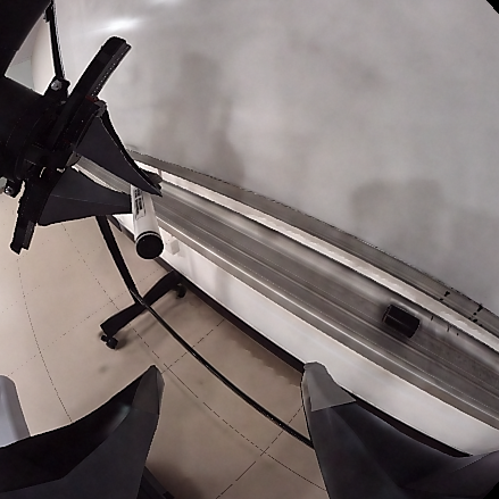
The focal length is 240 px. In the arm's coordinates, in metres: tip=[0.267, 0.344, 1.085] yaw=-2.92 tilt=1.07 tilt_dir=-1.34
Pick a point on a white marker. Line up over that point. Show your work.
White marker: at (143, 230)
Spot straight below the gripper: (238, 451)
Error right in the picture: about -0.048 m
Error up in the picture: about 0.071 m
Picture right, in the arm's axes = (cos(yaw), sin(yaw)) = (cos(-2.92), sin(-2.92)) = (-0.976, -0.220)
Picture up, in the arm's axes = (-sin(yaw), cos(yaw)) = (0.220, -0.976)
Move = error right * picture right + error up * picture up = -0.048 * (-0.976, -0.220) + 0.071 * (0.220, -0.976) = (0.062, -0.059) m
Target = tip + move = (0.267, 0.344) + (0.062, -0.059) = (0.329, 0.285) m
Length of the move = sqrt(0.062^2 + (-0.059)^2) = 0.086 m
Already lined up (within 0.02 m)? 0.086 >= 0.02, so no
